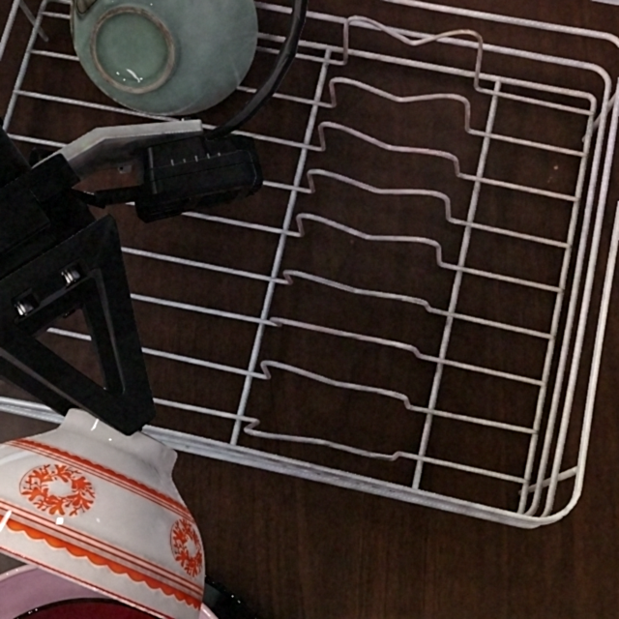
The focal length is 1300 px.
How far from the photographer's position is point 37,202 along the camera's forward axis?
48.1 centimetres

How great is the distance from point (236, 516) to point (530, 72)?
0.347 meters

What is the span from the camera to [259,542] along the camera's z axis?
2.515ft

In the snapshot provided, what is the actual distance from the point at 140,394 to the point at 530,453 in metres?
0.324

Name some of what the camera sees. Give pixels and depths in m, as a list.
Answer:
- white wire dish rack (407, 492): 0.658 m

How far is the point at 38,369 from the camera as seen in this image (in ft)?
1.585

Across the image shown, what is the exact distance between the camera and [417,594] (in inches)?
29.69

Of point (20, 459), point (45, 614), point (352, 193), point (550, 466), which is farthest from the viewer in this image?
point (352, 193)

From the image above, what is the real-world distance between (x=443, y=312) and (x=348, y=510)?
0.130 meters

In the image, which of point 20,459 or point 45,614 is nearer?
point 20,459

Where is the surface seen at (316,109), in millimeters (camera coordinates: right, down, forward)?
(5, -126, 824)

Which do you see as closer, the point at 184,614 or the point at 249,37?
the point at 184,614

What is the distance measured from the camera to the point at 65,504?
46.3 centimetres

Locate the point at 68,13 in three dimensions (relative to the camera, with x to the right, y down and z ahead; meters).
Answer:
(-0.163, -0.201, 0.883)

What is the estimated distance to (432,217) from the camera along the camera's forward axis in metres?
0.827

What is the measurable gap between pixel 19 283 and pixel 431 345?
0.372 m

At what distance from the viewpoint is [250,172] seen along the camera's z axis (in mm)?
538

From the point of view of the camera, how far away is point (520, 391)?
790mm
